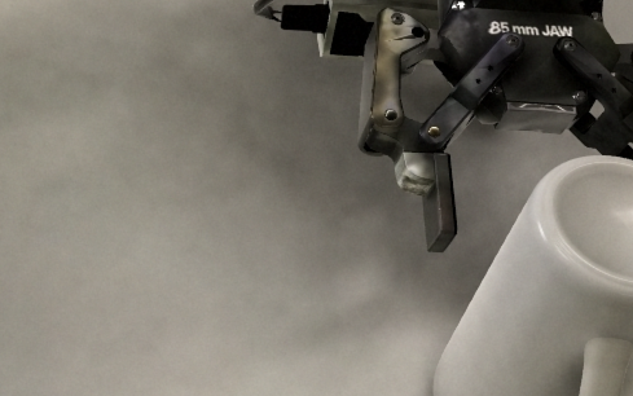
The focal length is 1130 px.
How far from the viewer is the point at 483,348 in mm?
440

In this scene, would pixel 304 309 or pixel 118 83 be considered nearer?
pixel 304 309

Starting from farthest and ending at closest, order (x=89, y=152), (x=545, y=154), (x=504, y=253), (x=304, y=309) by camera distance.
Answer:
(x=545, y=154), (x=89, y=152), (x=304, y=309), (x=504, y=253)

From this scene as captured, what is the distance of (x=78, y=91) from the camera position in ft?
1.92

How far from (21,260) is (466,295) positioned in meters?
0.20

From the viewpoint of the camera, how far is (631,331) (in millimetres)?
393

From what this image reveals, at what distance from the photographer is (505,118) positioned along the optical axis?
0.48 m

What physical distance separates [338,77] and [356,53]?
0.03 metres

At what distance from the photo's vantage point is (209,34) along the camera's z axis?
627mm

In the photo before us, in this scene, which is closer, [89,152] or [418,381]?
[418,381]

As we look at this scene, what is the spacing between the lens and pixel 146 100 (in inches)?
23.12

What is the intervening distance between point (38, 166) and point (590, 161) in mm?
269

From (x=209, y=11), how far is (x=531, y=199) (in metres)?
0.29

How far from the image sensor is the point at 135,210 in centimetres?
53.9

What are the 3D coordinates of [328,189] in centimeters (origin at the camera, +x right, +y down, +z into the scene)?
(0.6, -0.4, 56.5)

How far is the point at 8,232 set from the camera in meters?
0.52

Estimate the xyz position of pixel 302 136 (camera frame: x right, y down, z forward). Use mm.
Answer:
(-7, -32, 586)

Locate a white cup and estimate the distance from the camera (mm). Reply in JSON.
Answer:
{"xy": [588, 220], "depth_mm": 402}
